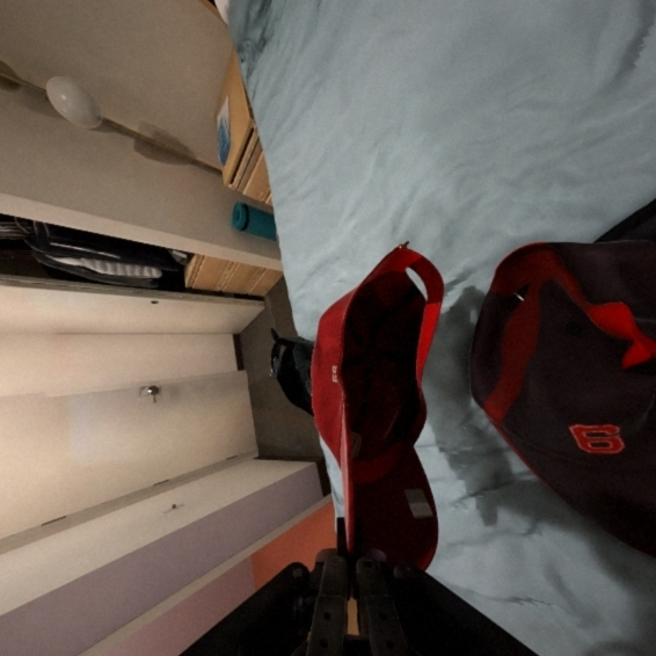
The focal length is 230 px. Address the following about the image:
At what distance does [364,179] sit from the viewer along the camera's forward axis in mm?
468

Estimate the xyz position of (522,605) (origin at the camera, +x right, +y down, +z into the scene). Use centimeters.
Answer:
(23.2, 33.1, 23.8)

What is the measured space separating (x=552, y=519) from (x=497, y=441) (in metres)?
0.092

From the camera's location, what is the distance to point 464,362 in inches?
12.10

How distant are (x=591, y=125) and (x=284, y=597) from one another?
0.458 meters

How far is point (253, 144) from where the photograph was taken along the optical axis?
3.948 feet

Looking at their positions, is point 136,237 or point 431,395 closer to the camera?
point 431,395

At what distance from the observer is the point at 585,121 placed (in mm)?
235

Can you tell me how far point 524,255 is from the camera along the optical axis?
237 mm

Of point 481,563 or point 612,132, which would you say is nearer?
point 612,132

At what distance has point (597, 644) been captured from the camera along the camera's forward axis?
0.192 metres

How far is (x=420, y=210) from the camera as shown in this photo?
35.9cm

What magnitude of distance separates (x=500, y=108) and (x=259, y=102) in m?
0.855

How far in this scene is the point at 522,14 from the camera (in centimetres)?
28.2

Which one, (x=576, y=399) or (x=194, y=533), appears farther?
(x=194, y=533)

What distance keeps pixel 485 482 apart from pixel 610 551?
11.0 centimetres

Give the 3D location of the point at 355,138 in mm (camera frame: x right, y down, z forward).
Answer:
(61, -377, 484)
